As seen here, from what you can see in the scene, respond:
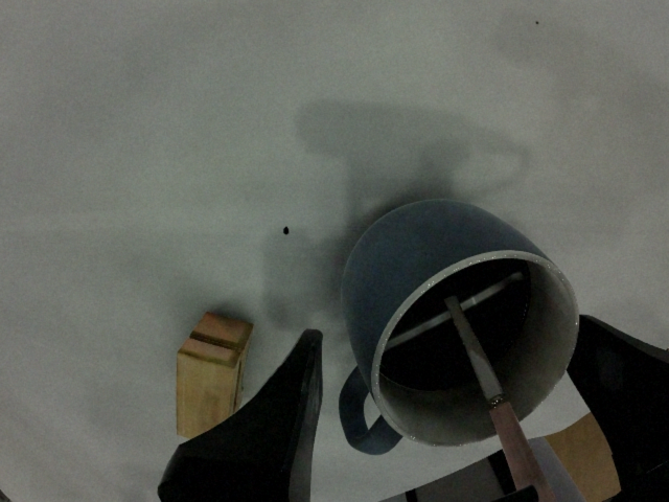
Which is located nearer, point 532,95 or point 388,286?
point 388,286

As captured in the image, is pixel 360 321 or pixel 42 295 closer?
pixel 360 321

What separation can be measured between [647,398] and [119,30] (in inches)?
11.40

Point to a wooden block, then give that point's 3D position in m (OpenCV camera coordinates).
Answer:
(204, 367), at (-0.061, 0.055, 0.150)

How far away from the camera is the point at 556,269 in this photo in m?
0.094

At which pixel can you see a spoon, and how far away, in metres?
[530,469], 0.092 metres

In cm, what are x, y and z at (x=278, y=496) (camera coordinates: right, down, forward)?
(-0.8, 3.5, 4.0)

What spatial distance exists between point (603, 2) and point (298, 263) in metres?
0.270

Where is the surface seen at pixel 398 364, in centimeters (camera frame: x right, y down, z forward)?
(2.9, 5.1, 15.0)

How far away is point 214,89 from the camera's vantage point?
15.8cm

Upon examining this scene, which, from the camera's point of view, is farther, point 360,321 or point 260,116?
point 260,116

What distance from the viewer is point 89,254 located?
180 mm

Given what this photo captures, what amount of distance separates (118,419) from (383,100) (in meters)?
0.293

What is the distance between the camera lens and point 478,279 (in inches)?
5.49

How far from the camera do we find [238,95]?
0.523ft

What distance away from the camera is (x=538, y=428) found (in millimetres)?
227

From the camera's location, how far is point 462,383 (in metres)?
0.154

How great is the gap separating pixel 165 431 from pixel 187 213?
0.171 m

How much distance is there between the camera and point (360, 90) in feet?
0.526
